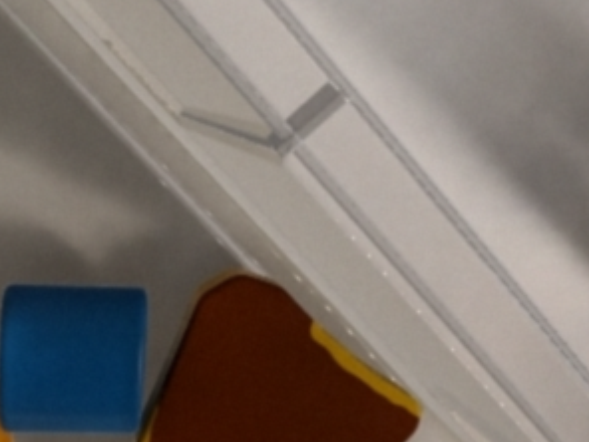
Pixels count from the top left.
<question>Let me know the depth of the toy steak seen at (269, 433).</question>
<answer>19.5 cm</answer>
<question>Determine whether the blue block seen at (54, 349) is positioned at a distance of less than 8 cm from the camera.</question>
<answer>no</answer>
<question>How far back from the lens is point (347, 353)?</question>
<answer>19.6 cm</answer>
<question>Distance of point (325, 397) from camera < 25 cm?</question>
<answer>yes</answer>
<question>40 cm — is point (552, 74) closer than that to the camera?</question>
<answer>yes</answer>
<question>Which has the larger depth value, point (570, 60) or point (22, 371)?</question>
<answer>point (570, 60)</answer>
<question>Tell me which of point (520, 267) and point (144, 311) sits nearer to the lens.</question>
<answer>point (144, 311)</answer>
